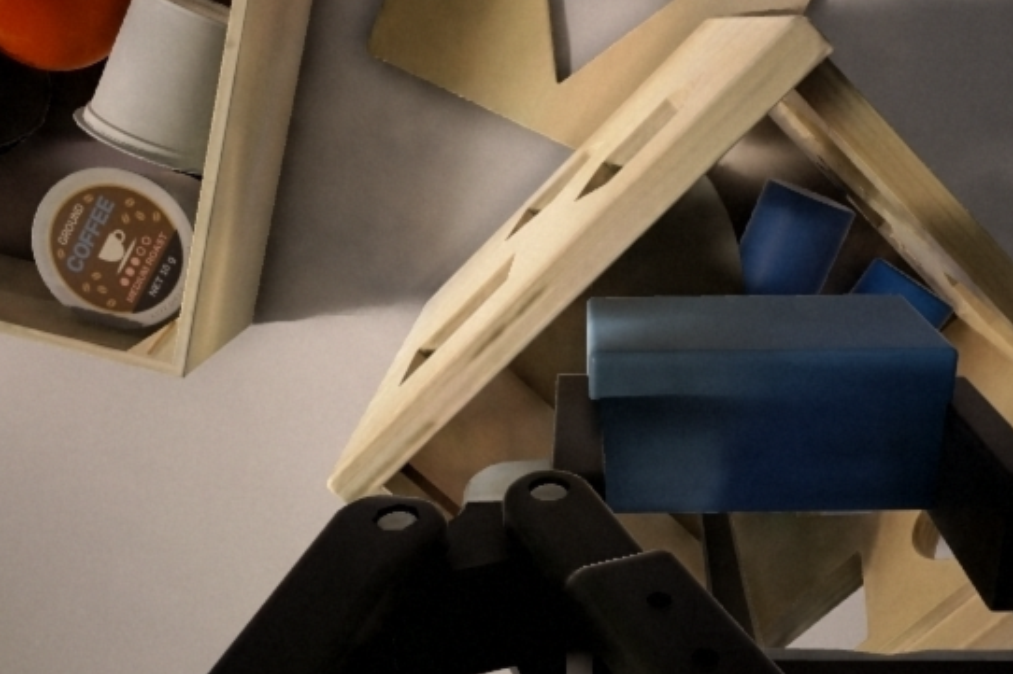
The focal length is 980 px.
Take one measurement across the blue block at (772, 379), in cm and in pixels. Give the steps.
Real span: about 3.8 cm
Edge pixels: (772, 295), (772, 511)
Span in the image = 511 - 295 = 216 px
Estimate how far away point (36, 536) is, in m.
0.377
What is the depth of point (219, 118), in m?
0.273
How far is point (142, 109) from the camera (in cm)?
28.3
